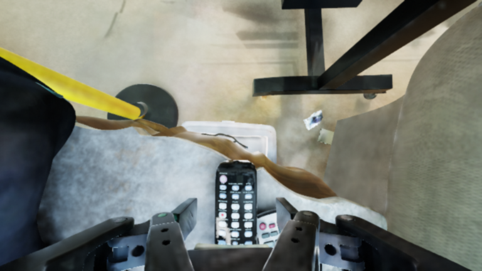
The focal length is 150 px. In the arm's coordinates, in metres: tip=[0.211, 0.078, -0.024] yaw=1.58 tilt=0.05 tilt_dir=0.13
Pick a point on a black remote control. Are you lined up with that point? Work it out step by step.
Black remote control: pixel (235, 212)
Where the gripper would land: (237, 197)
Offset right in the picture ≈ -0.003 m
Offset up in the picture ≈ -0.016 m
Picture right, in the arm's axes = (cos(yaw), sin(yaw)) = (cos(1.58), sin(1.58)) = (-0.009, 1.000)
Picture up, in the arm's axes = (-sin(yaw), cos(yaw)) = (-1.000, -0.009)
Move = offset right × picture right + offset up × picture up = -0.003 × (-0.009, 1.000) + (-0.016) × (-1.000, -0.009) = (0.016, -0.003) m
Target = tip + move = (0.211, 0.078) + (0.016, -0.003) = (0.227, 0.075) m
Length of the move = √(0.016² + (-0.003)²) = 0.016 m
Lined up (within 0.02 m)? 0.016 < 0.02, so yes
